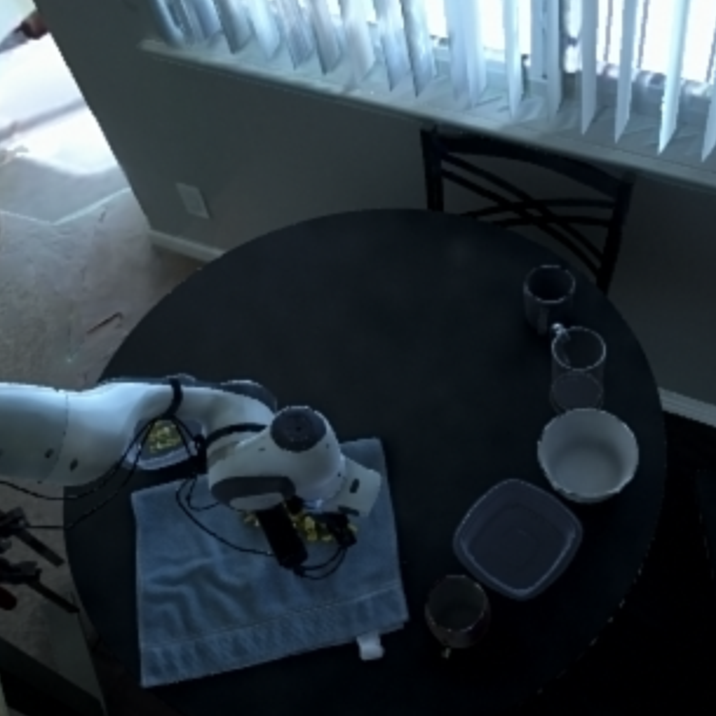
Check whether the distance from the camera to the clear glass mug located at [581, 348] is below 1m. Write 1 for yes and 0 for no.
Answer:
0
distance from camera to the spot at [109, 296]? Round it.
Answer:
2.9m
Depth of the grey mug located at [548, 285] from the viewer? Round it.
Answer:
1.6m
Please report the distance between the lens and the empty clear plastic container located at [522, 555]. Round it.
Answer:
1.4m
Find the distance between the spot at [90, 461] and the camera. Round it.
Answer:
1.1m
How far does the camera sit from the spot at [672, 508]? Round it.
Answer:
2.2m
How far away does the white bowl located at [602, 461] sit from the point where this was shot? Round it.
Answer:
1.5m
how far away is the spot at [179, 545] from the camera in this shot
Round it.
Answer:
1.5m
